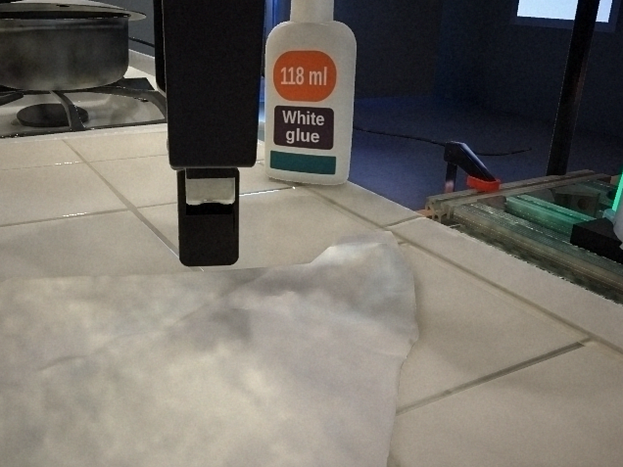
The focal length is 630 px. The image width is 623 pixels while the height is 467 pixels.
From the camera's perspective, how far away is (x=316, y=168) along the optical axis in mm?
415

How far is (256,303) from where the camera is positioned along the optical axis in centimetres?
24.6

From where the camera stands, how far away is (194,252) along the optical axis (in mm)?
233

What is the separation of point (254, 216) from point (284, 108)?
8.7cm

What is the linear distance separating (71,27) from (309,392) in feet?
1.69

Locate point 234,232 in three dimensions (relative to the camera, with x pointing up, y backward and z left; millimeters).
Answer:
(0, -233, 28)

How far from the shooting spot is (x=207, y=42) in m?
0.17

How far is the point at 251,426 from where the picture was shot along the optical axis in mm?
178

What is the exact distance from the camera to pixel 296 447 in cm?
17.3

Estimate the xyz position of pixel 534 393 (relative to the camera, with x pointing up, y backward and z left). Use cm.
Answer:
(-5.3, -20.9, -7.4)

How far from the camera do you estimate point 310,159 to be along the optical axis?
41.4 centimetres

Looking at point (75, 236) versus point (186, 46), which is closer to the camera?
point (186, 46)

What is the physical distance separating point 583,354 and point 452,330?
48 millimetres

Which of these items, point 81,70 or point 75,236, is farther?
point 81,70

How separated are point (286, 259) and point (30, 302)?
0.374 feet

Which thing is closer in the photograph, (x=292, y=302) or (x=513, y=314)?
(x=292, y=302)

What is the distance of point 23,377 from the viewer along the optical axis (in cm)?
19.2

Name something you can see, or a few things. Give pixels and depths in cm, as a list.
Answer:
- white glue bottle (296,82): 39.8 cm
- silver pot (44,57): 59.1 cm
